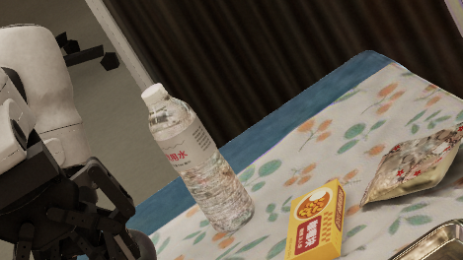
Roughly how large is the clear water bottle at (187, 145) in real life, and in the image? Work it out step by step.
True size ~ 19.5 cm
Edge pixels: (159, 102), (241, 227)
Size in pixels = sqrt((241 - 159)**2 + (227 - 102)**2) = 149 px
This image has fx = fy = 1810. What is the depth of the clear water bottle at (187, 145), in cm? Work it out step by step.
Depth = focal length * true size / size in pixels = 1810 * 19.5 / 149 = 236.9 cm
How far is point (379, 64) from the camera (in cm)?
251.1
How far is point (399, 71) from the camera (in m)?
2.45
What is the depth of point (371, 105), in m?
2.40
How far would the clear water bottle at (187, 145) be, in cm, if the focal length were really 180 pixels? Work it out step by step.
Depth = focal length * true size / size in pixels = 180 * 19.5 / 149 = 23.6 cm
